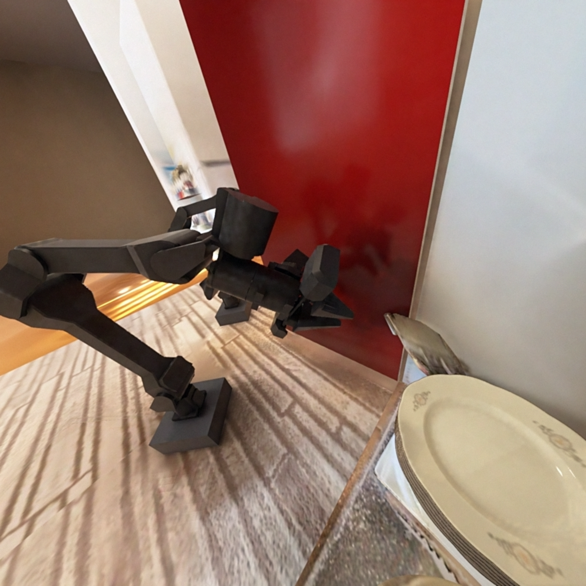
**Can you tell how far point (x=363, y=342) is from the camera?
[A] 944 millimetres
[B] 263 millimetres
[C] 403 millimetres
[D] 617 millimetres**
[C] 403 millimetres

**Can you tell how far point (x=412, y=182) is from the camera?
[A] 654 millimetres
[B] 208 millimetres
[C] 1159 millimetres
[D] 368 millimetres**
[B] 208 millimetres

**Can you tell how far point (x=425, y=401) is from the camera?
[A] 246 millimetres
[B] 115 millimetres
[C] 168 millimetres**
[A] 246 millimetres

**Can you tell how far point (x=45, y=256) is from the camera?
[A] 117 millimetres
[B] 217 millimetres
[C] 399 millimetres**
[B] 217 millimetres

**Can you tell how far point (x=364, y=147) is from the camera?
[A] 350 millimetres
[B] 219 millimetres**
[B] 219 millimetres

**Can you tell how far point (x=352, y=412) is from the camera?
[A] 666 millimetres
[B] 267 millimetres
[C] 421 millimetres**
[C] 421 millimetres

**From this vantage point, how far off is point (x=453, y=472)?
[A] 125 millimetres
[B] 193 millimetres
[C] 299 millimetres
[D] 462 millimetres**
[B] 193 millimetres

**Distance between point (x=352, y=412) and point (x=45, y=256) please
[A] 278 millimetres
[B] 598 millimetres**
[B] 598 millimetres

